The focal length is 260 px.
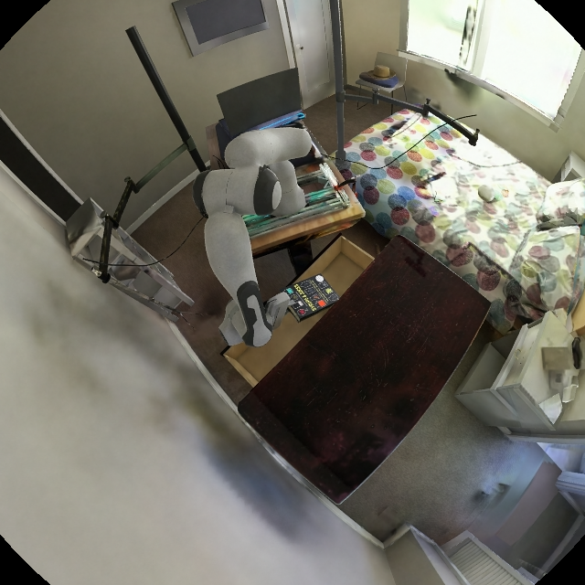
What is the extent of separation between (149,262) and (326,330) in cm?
139.4

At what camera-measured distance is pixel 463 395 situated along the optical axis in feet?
4.082

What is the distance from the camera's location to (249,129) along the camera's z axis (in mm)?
1015

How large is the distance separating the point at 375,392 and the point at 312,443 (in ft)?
0.855

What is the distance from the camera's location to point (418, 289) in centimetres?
88.7

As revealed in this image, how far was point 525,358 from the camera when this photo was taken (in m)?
0.866

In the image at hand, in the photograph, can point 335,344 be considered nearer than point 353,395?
No

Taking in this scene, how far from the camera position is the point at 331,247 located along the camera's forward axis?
1.189 m

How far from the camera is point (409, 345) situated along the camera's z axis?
813mm

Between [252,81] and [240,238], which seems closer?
[240,238]

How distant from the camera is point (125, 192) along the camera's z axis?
0.758 metres

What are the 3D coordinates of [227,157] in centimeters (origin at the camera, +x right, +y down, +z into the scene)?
(-15.5, -32.0, 55.2)

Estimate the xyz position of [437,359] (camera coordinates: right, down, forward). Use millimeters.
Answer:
(493, 229, 777)

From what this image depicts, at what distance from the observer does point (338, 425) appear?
74.7 centimetres

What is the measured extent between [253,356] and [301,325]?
0.262 meters

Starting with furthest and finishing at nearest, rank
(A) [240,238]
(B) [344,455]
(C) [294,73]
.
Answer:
(C) [294,73], (B) [344,455], (A) [240,238]

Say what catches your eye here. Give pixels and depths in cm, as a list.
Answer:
- black book (312, 296): 103.0 cm
- open laptop computer (281, 106): 97.3 cm

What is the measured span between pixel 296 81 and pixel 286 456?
4.735 ft
